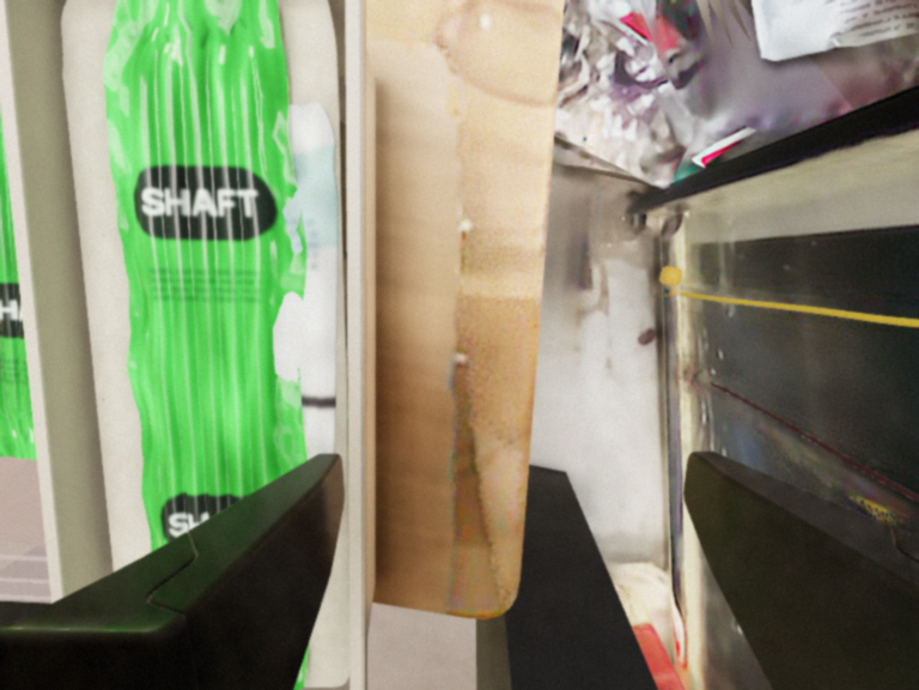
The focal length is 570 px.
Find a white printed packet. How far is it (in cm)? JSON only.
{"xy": [294, 325], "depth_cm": 20.3}
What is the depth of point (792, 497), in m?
0.08
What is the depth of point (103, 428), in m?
0.21
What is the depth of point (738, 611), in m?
0.09
